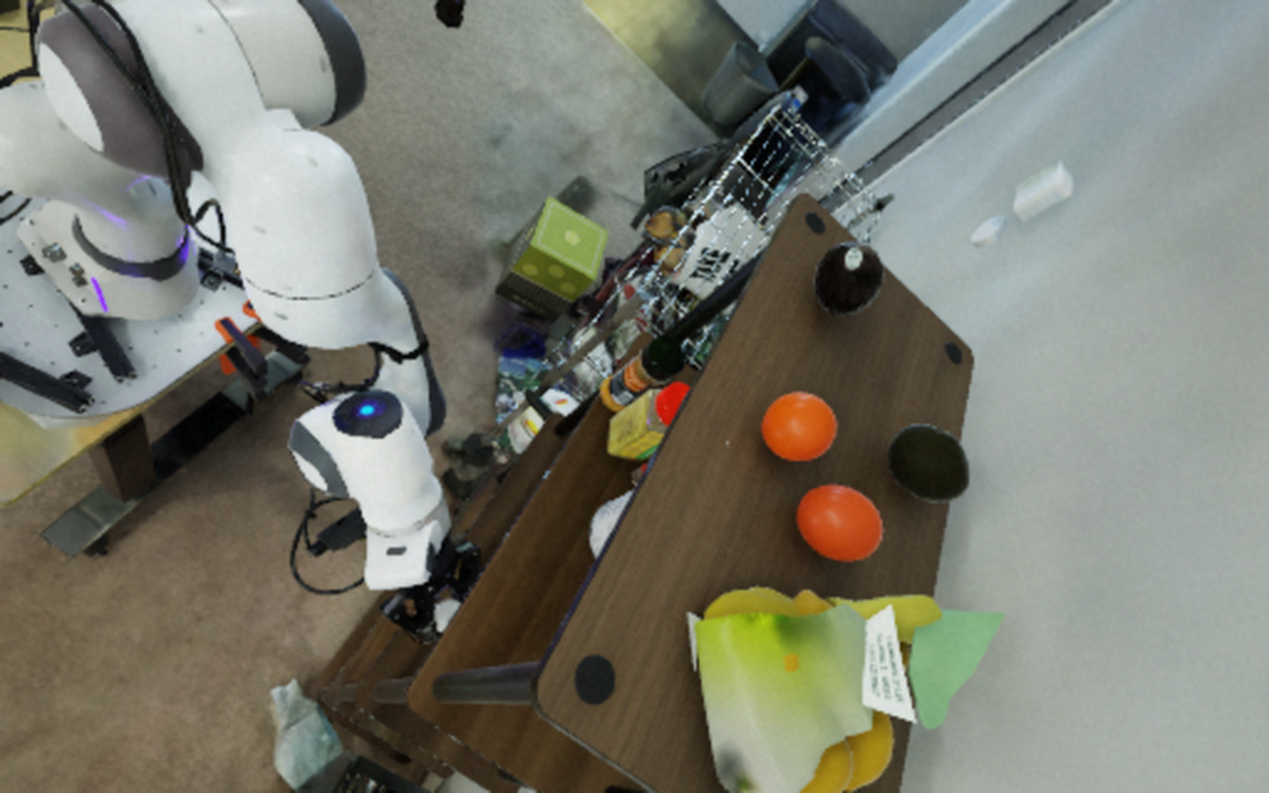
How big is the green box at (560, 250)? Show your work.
Physical size: about 35.7 cm
Edge pixels: (527, 309), (580, 215)
Apparent size = sqrt((580 - 527)^2 + (309 - 215)^2) = 108 px
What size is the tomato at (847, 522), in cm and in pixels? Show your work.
Physical size: about 6.3 cm
Edge pixels: (798, 522), (881, 522)
Apparent size = 881 - 798 = 83 px
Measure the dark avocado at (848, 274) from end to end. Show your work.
Physical size: about 7.0 cm
Edge pixels: (848, 242), (848, 314)
Apparent size = 314 - 242 = 72 px
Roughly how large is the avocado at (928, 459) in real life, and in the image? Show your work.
Physical size: about 6.8 cm
Edge pixels: (928, 424), (928, 499)
Apparent size = 499 - 424 = 75 px
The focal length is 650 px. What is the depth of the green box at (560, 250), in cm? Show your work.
Depth = focal length * physical size / apparent size = 650 * 35.7 / 108 = 214.9 cm
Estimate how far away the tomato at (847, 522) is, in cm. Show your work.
Depth = focal length * physical size / apparent size = 650 * 6.3 / 83 = 49.3 cm
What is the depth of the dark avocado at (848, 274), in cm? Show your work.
Depth = focal length * physical size / apparent size = 650 * 7.0 / 72 = 63.2 cm
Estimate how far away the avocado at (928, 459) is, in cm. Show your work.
Depth = focal length * physical size / apparent size = 650 * 6.8 / 75 = 58.9 cm
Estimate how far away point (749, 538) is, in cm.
50.6
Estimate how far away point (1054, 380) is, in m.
0.823
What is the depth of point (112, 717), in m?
1.325
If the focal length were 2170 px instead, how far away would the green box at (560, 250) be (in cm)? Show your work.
Depth = focal length * physical size / apparent size = 2170 * 35.7 / 108 = 717.3 cm
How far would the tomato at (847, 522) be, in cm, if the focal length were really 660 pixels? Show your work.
Depth = focal length * physical size / apparent size = 660 * 6.3 / 83 = 50.1 cm
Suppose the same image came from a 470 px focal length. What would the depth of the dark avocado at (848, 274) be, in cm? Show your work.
Depth = focal length * physical size / apparent size = 470 * 7.0 / 72 = 45.7 cm
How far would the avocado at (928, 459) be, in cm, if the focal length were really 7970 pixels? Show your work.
Depth = focal length * physical size / apparent size = 7970 * 6.8 / 75 = 722.6 cm
